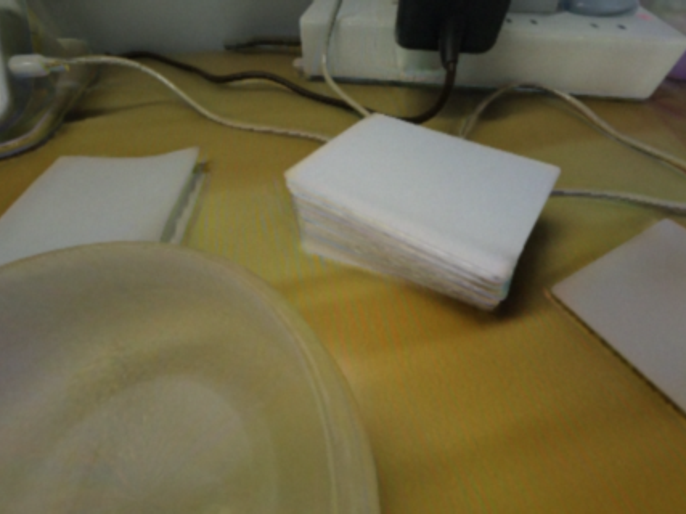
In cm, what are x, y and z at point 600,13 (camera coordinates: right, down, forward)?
(13.5, -12.8, 14.9)

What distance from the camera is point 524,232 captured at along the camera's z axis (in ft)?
0.215

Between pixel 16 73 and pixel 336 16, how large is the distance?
0.140m

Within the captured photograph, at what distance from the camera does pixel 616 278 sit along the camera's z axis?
80 mm

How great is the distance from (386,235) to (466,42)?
0.091 metres

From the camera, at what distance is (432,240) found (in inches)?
2.57

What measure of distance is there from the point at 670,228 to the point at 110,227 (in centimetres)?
17.4

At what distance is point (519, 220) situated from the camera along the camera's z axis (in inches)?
2.67

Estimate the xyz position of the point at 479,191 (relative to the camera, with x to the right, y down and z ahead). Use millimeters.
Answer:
(36, -17, 74)

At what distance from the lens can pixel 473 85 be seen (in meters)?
0.157

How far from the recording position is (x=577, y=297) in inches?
3.01

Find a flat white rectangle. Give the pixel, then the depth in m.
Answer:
(645, 302), 0.075 m

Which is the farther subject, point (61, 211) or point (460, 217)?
point (61, 211)

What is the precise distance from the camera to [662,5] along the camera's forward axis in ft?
0.534

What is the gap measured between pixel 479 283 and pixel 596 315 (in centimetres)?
3.4

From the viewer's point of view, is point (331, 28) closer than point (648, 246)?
No

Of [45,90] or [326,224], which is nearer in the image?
[326,224]

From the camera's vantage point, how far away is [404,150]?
0.086m
